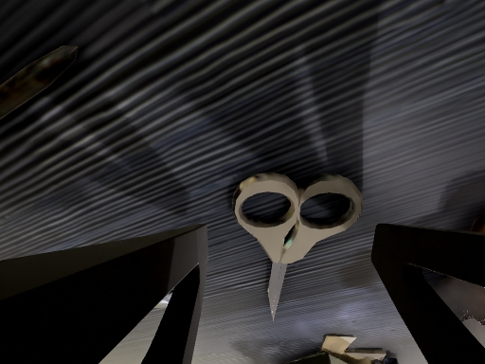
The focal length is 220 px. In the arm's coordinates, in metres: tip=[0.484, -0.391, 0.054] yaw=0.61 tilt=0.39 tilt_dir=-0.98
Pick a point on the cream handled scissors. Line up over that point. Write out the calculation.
Cream handled scissors: at (303, 241)
Where the gripper would land: (287, 226)
Gap right in the picture ≈ 0.007 m
Gap up in the picture ≈ -0.009 m
Picture right, in the arm's axes = (cos(yaw), sin(yaw)) = (cos(0.61), sin(0.61)) = (0.820, 0.573)
Picture up, in the arm's axes = (-sin(yaw), cos(yaw)) = (-0.573, 0.820)
Move = gap right × picture right + gap up × picture up = 0.007 × (0.820, 0.573) + (-0.009) × (-0.573, 0.820) = (0.011, -0.003) m
Target = tip + move = (0.484, -0.391) + (0.011, -0.003) = (0.495, -0.394) m
Distance to move = √(0.011² + (-0.003)²) = 0.011 m
Lined up to begin with (within 0.02 m)? 0.011 < 0.02, so yes
